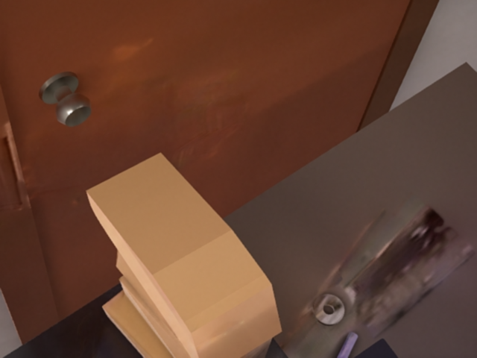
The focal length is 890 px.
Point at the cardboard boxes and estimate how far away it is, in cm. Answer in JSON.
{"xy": [211, 318], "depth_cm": 99.3}
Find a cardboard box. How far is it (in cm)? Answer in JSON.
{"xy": [163, 330], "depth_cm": 116.5}
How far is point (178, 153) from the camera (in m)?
1.623
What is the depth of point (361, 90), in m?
1.908
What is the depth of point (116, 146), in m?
1.463
